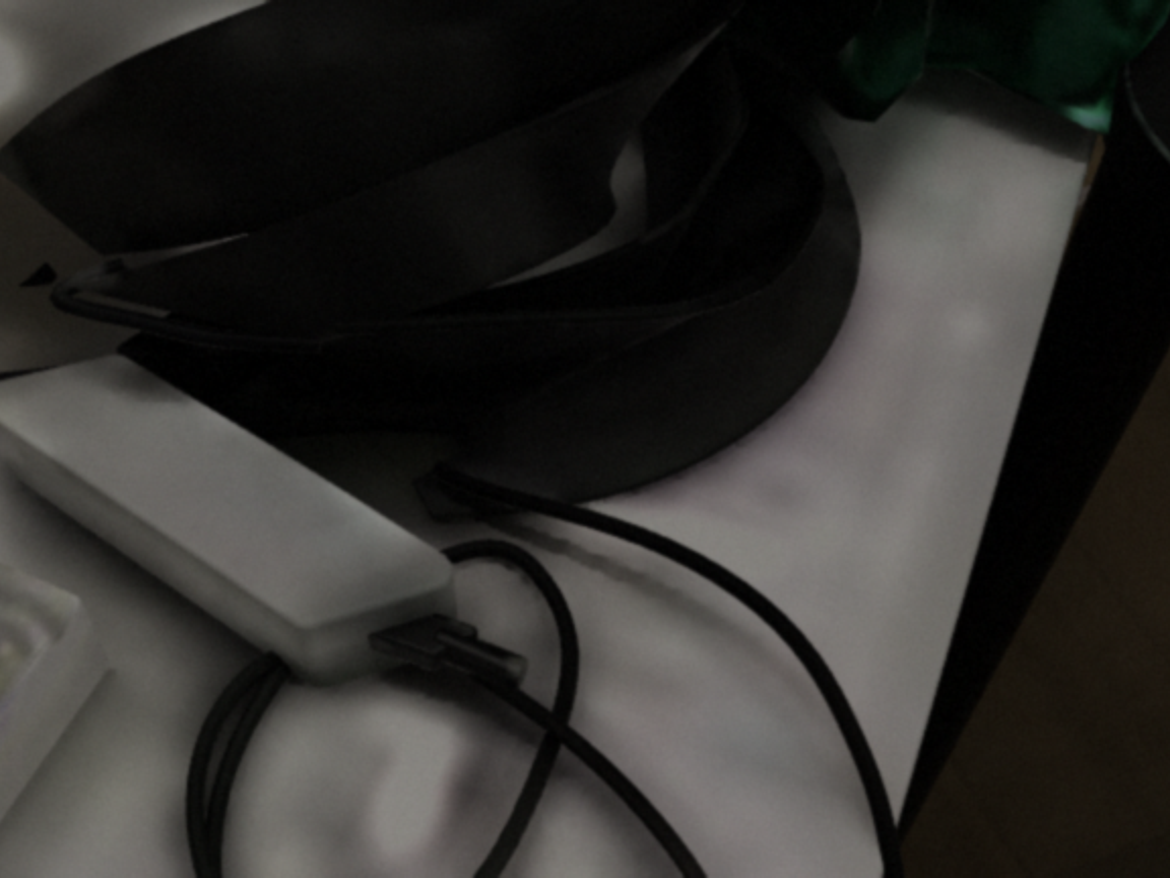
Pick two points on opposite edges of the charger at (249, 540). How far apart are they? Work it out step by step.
True size ≈ 4.0 cm
Endpoints: (205, 610), (299, 463)
Size in pixels = √((299 - 205)² + (610 - 463)²) = 174 px
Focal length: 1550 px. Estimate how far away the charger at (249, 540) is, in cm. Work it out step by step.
Depth = focal length × true size / size in pixels = 1550 × 4.0 / 174 = 35.6 cm
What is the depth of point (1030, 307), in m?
0.385
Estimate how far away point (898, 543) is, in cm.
34.7
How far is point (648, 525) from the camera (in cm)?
35.5
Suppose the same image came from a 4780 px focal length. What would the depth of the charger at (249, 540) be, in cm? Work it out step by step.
Depth = focal length × true size / size in pixels = 4780 × 4.0 / 174 = 109.9 cm
